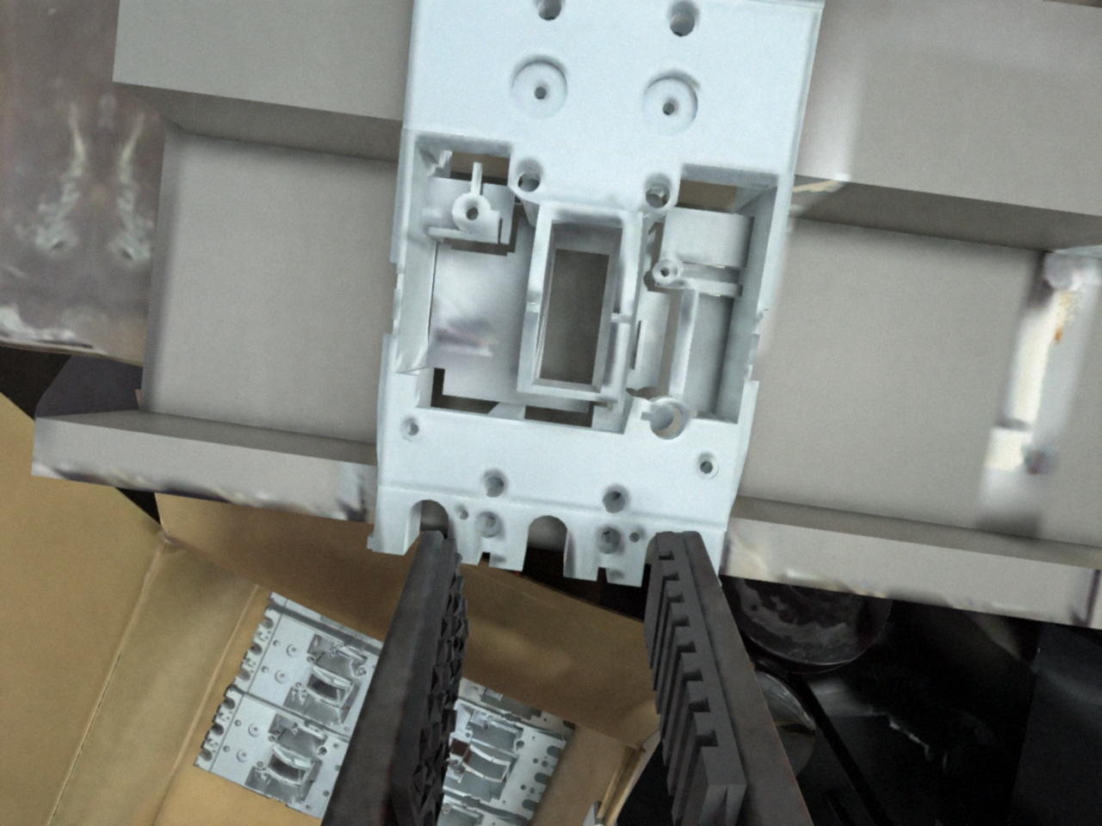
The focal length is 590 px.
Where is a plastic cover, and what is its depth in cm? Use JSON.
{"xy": [730, 110], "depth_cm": 11.1}
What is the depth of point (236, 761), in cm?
50.3
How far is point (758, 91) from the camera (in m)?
0.11
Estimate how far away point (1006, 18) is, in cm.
13.9
